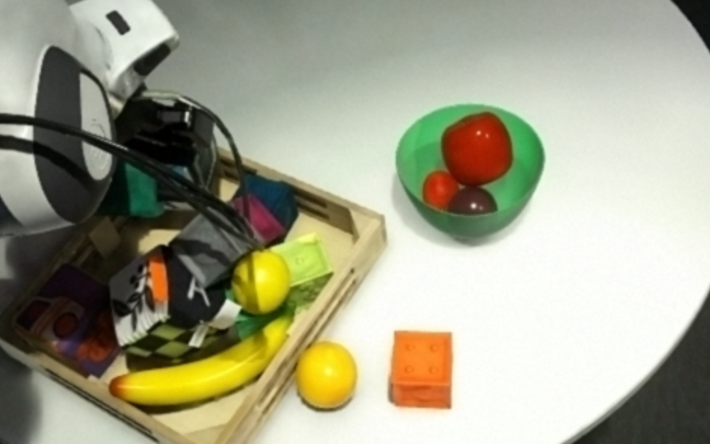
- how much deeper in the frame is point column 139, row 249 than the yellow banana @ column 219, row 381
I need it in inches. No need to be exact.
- Point column 139, row 249 sits 6 inches further back.
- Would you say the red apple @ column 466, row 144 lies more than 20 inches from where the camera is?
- yes
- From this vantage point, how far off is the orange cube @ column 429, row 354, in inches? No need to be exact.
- That's 29 inches.
